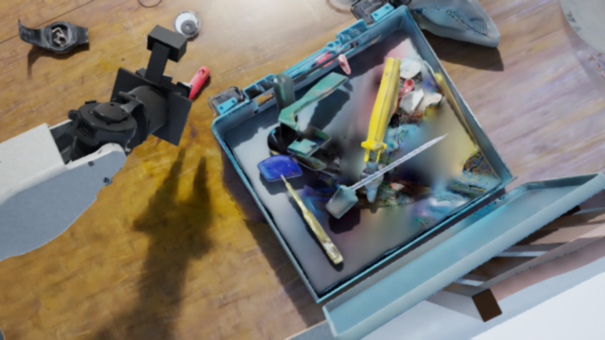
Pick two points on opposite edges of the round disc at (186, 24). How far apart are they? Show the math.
Actual size: about 3.6 cm
Edge pixels: (178, 16), (195, 32)
Size in the image = sqrt((195 - 178)^2 + (32 - 16)^2) = 23 px
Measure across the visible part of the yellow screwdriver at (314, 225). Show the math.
Actual size: about 14.5 cm
Edge pixels: (281, 174), (339, 262)
Size in the image = sqrt((339 - 281)^2 + (262 - 174)^2) = 105 px
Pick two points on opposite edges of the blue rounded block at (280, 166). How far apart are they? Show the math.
Actual size: about 5.2 cm
Edge pixels: (260, 171), (296, 163)
Size in the image = sqrt((296 - 260)^2 + (171 - 163)^2) = 37 px
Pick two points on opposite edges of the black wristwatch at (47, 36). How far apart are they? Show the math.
Actual size: about 10.0 cm
Edge pixels: (18, 35), (87, 38)
Size in the image = sqrt((87 - 18)^2 + (38 - 35)^2) = 69 px
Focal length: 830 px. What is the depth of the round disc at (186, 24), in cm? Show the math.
Depth = focal length * actual size / size in the image = 830 * 3.6 / 23 = 129.9 cm
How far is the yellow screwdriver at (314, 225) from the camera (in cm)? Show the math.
Depth = focal length * actual size / size in the image = 830 * 14.5 / 105 = 114.6 cm
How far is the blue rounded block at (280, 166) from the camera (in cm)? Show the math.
Depth = focal length * actual size / size in the image = 830 * 5.2 / 37 = 116.6 cm
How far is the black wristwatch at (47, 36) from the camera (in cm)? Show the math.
Depth = focal length * actual size / size in the image = 830 * 10.0 / 69 = 120.3 cm
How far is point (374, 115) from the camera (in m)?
1.13
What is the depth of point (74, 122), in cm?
95.2
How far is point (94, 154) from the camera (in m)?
0.90
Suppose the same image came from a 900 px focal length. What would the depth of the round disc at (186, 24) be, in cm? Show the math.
Depth = focal length * actual size / size in the image = 900 * 3.6 / 23 = 140.9 cm
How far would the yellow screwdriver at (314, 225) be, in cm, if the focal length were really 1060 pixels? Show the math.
Depth = focal length * actual size / size in the image = 1060 * 14.5 / 105 = 146.4 cm
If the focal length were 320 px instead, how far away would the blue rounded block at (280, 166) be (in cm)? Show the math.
Depth = focal length * actual size / size in the image = 320 * 5.2 / 37 = 45.0 cm
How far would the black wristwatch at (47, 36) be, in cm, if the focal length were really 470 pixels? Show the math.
Depth = focal length * actual size / size in the image = 470 * 10.0 / 69 = 68.1 cm
